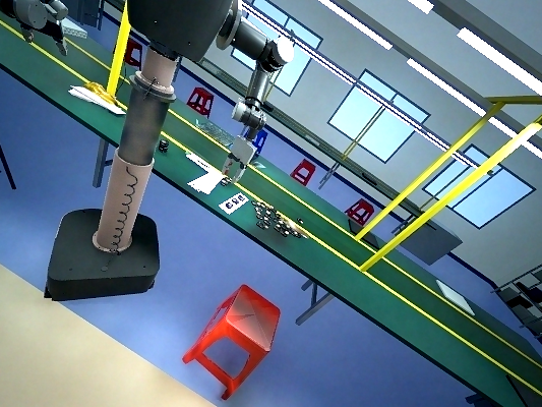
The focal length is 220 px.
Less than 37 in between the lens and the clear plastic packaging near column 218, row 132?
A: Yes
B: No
B: No
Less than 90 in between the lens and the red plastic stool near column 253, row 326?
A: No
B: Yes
B: Yes
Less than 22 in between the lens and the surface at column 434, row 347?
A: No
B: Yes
A: No
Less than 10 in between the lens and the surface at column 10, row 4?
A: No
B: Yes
A: No
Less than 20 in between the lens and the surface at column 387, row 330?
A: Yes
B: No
B: No
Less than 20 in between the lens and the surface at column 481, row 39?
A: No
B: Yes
A: No
